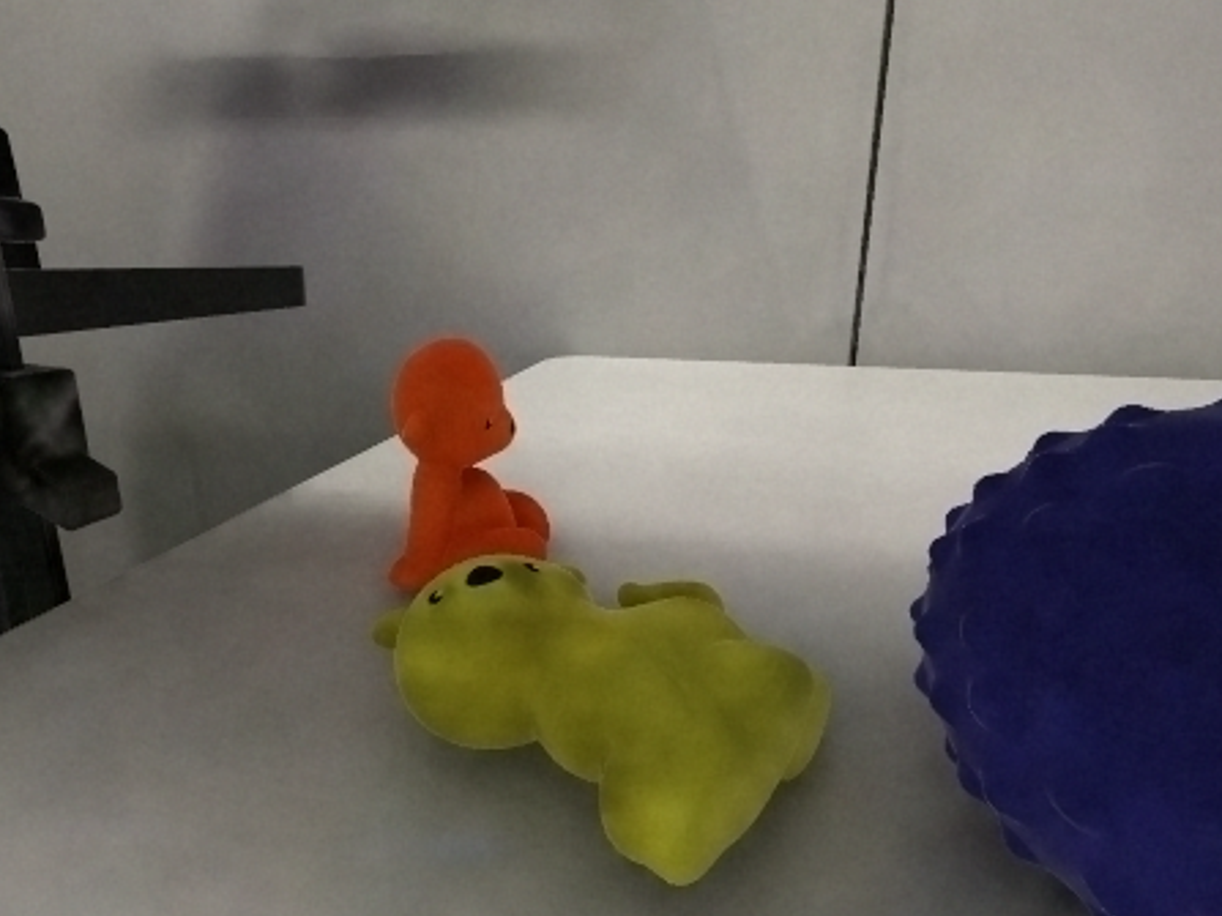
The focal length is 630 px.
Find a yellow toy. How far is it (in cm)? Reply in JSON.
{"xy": [649, 728], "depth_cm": 10.4}
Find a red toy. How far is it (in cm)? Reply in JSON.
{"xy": [430, 384], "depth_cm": 19.6}
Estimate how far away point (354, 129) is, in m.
0.748
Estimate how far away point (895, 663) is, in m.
0.168
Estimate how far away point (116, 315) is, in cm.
27.8
